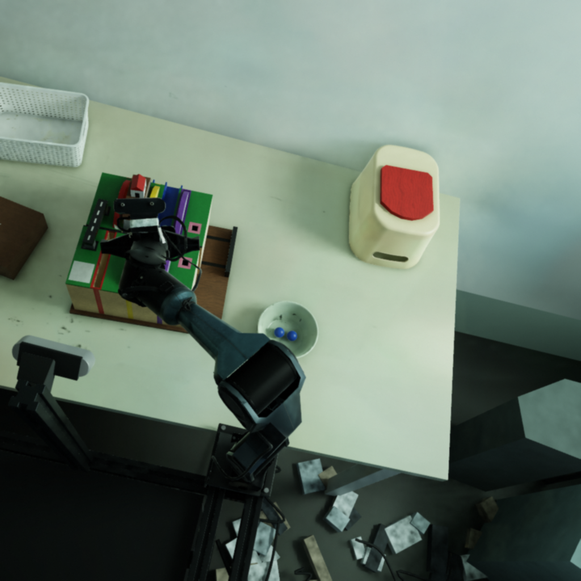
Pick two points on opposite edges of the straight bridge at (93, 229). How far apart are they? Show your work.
Physical span ≈ 10.0 cm
Opposite edges: (87, 247), (104, 199)
Span in pixels = √((104 − 87)² + (247 − 199)²) = 51 px
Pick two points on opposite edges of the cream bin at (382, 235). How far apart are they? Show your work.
Physical span ≈ 27.7 cm
Opposite edges: (392, 267), (397, 145)
Span in pixels = √((397 − 392)² + (267 − 145)²) = 122 px
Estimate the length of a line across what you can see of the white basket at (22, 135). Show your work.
Physical span ≈ 16.4 cm
Opposite edges: (37, 163), (46, 88)
Span in pixels = √((46 − 37)² + (163 − 88)²) = 76 px
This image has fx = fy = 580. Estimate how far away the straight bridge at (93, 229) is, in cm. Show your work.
Distance from the camera = focal length × physical span / span in pixels = 580 × 10.0 / 51 = 113.7 cm
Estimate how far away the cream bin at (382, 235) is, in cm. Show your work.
Distance from the camera = focal length × physical span / span in pixels = 580 × 27.7 / 122 = 131.7 cm
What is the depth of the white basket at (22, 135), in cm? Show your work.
Distance from the camera = focal length × physical span / span in pixels = 580 × 16.4 / 76 = 125.2 cm
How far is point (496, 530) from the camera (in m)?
1.80
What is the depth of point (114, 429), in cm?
181.0
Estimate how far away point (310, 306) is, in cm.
128.1
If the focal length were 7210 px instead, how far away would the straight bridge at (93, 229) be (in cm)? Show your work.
Distance from the camera = focal length × physical span / span in pixels = 7210 × 10.0 / 51 = 1413.7 cm
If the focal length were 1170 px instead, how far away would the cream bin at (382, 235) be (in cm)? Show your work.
Distance from the camera = focal length × physical span / span in pixels = 1170 × 27.7 / 122 = 265.6 cm
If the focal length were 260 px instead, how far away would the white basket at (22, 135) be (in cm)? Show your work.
Distance from the camera = focal length × physical span / span in pixels = 260 × 16.4 / 76 = 56.1 cm
